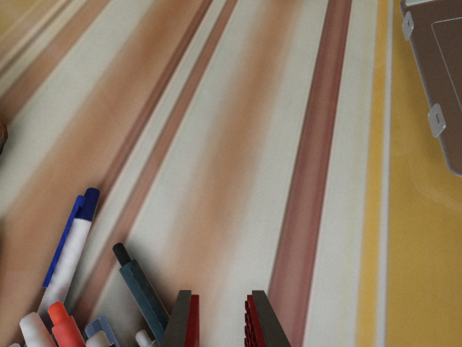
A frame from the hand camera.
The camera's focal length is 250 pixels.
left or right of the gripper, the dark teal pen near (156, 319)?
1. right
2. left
2. left
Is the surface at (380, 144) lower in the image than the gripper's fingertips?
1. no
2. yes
1. no
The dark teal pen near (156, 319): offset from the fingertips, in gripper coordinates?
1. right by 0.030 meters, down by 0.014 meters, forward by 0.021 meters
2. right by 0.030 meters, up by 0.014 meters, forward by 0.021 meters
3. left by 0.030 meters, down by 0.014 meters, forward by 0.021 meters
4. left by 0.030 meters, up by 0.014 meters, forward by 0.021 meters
3. left by 0.030 meters, down by 0.014 meters, forward by 0.021 meters
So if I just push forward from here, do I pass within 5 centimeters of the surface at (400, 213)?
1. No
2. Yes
1. No
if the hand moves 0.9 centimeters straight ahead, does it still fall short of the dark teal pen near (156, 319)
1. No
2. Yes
2. Yes
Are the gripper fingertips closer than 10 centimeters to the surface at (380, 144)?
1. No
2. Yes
1. No
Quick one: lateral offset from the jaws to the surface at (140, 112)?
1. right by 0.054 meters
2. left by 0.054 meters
2. left by 0.054 meters
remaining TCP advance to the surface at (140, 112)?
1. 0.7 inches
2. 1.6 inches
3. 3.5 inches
3. 3.5 inches
